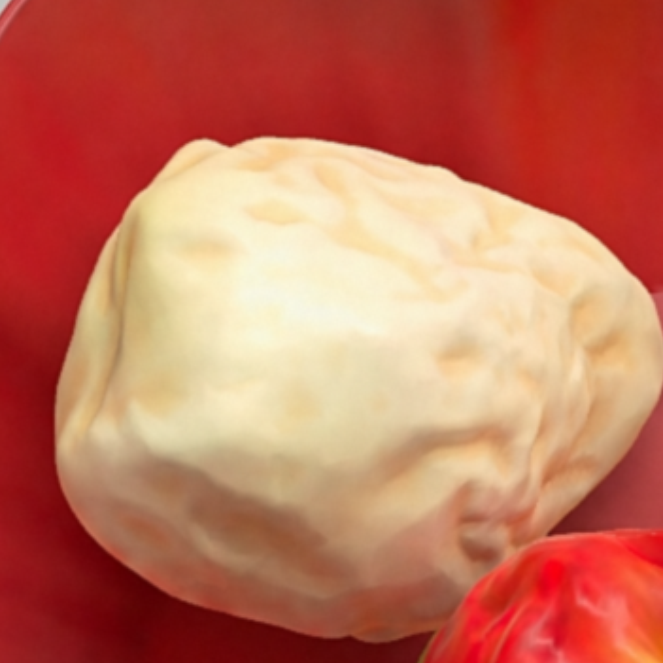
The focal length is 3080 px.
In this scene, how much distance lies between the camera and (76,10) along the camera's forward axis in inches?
16.46

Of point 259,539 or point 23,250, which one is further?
point 23,250

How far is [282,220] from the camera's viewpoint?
1.269ft

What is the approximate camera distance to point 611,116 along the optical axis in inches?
17.68

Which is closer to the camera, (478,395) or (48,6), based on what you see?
(478,395)

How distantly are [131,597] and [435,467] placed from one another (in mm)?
70

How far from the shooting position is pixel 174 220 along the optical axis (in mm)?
385

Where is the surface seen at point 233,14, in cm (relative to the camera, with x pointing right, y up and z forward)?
(-1.4, 4.4, 43.1)

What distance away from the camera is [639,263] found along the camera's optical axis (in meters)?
0.456

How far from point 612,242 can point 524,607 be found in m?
0.094

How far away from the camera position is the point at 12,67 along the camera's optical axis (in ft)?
1.357

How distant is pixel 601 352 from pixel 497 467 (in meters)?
0.032

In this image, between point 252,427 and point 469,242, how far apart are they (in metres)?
0.042

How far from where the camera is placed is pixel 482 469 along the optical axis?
15.38 inches

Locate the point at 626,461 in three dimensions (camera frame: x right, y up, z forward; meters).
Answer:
(0.043, -0.019, 0.450)

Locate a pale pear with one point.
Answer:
[450,416]

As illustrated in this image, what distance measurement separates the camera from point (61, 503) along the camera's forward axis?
1.422ft
